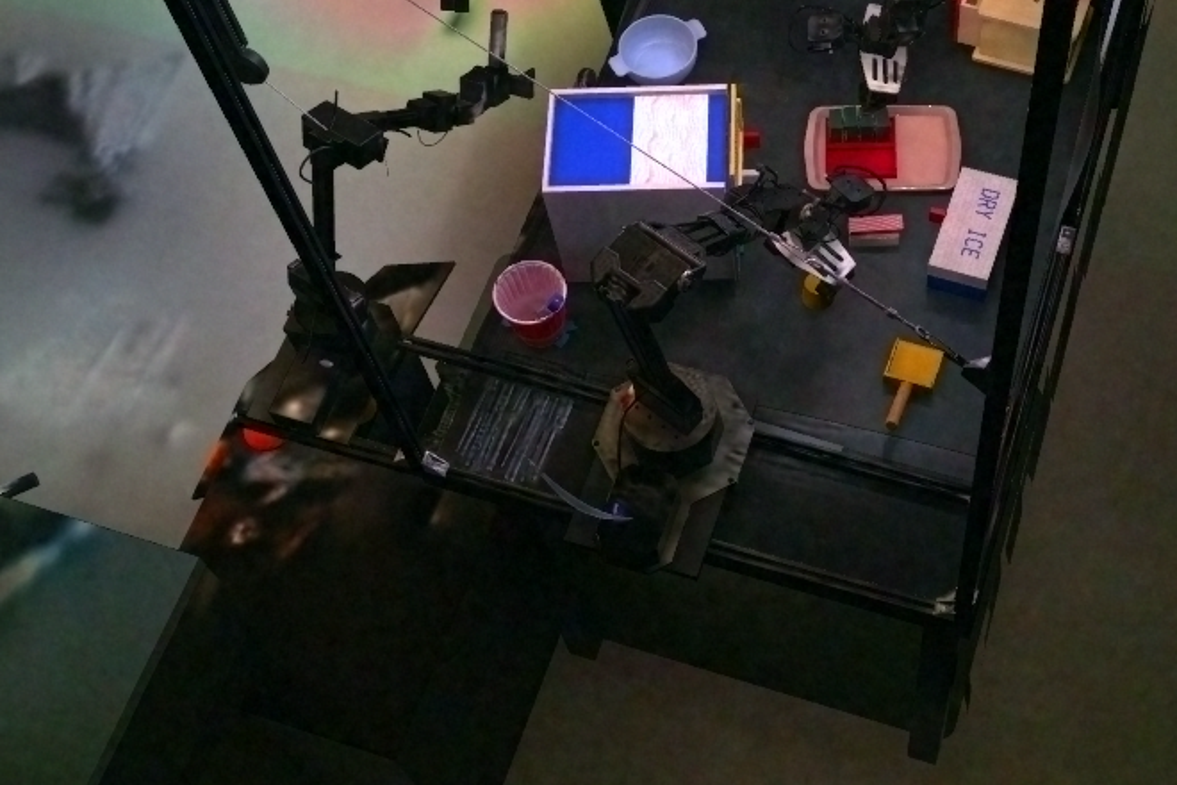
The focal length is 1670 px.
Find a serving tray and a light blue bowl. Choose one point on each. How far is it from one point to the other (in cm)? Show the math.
Serving tray: at (935, 131), depth: about 247.4 cm
Light blue bowl: at (648, 54), depth: about 258.8 cm
Gap across the image: about 44.9 cm
Depth gap = 258.8 - 247.4 = 11.4 cm
Straight-line distance = sqrt(gap across the image^2 + depth gap^2) = sqrt(44.9^2 + 11.4^2) = 46.3 cm
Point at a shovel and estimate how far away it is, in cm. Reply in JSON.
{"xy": [922, 375], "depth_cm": 228.2}
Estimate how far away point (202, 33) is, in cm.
145.3
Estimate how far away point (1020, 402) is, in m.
2.240
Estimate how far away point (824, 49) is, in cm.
226.3
